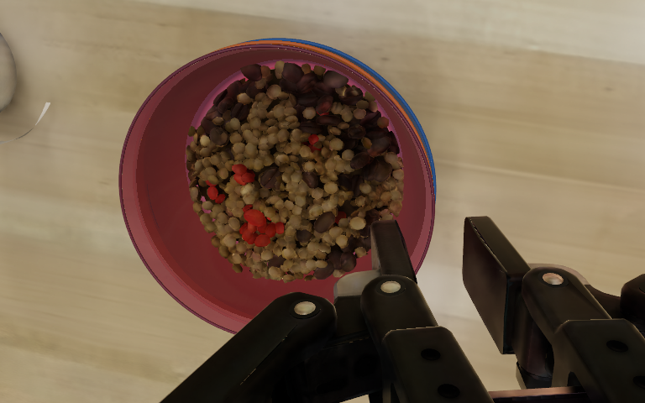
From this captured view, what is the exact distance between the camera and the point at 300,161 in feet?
0.788

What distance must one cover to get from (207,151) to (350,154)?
6.2 centimetres

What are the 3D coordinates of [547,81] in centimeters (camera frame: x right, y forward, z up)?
(9.5, 24.3, 5.1)

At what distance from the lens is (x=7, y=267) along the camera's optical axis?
0.328 m

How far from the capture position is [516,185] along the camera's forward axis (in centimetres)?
26.0

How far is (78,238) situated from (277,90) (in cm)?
15.6

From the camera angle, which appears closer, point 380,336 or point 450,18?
point 380,336

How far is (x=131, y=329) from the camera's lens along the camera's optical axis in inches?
12.90

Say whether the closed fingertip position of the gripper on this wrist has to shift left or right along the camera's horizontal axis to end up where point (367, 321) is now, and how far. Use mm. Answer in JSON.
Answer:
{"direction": "left", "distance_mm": 22}

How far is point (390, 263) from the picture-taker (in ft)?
0.448

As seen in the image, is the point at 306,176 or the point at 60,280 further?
the point at 60,280

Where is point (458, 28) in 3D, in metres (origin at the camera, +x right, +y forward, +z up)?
(0.057, 0.242, 0.073)

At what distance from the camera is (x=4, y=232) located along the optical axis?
320 mm

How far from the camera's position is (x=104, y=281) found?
0.320 meters

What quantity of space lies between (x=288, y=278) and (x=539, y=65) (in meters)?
0.141

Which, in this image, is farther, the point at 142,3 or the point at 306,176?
the point at 142,3

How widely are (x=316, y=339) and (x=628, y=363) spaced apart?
52 mm

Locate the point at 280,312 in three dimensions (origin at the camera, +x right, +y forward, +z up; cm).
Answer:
(-0.8, 11.3, -2.2)

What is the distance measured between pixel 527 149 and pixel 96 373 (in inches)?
10.76

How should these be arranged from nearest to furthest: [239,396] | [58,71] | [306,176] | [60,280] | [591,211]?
[239,396] → [306,176] → [591,211] → [58,71] → [60,280]

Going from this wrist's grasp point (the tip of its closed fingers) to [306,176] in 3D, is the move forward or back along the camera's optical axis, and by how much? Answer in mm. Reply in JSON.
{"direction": "forward", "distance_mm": 71}

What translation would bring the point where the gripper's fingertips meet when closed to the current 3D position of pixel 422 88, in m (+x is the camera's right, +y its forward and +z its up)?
(0.013, 0.087, 0.063)

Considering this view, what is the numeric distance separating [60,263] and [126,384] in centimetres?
8.3

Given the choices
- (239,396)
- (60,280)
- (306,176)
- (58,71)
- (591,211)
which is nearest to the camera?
(239,396)

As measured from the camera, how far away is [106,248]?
31.2 cm

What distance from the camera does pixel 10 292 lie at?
33.4cm

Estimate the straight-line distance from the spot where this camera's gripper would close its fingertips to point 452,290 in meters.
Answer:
0.126
